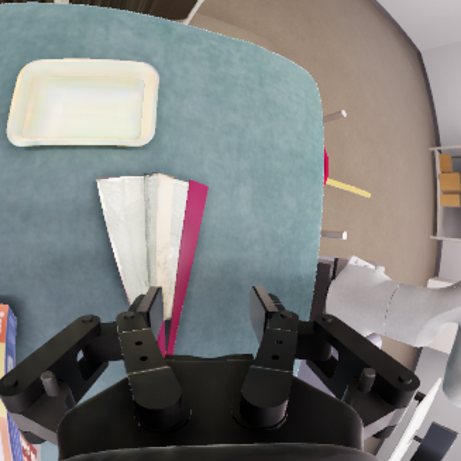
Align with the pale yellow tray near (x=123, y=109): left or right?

left

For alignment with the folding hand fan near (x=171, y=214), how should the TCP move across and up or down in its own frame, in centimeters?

left 4.2 centimeters and up 3.5 centimeters

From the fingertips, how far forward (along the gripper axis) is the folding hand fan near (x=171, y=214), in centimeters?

about 18.4 centimeters

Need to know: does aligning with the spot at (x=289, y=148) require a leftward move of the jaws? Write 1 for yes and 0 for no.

0

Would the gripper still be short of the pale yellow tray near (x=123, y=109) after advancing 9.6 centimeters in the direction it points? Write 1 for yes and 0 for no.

1

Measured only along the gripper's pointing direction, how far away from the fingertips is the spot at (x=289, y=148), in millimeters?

about 307 millimeters

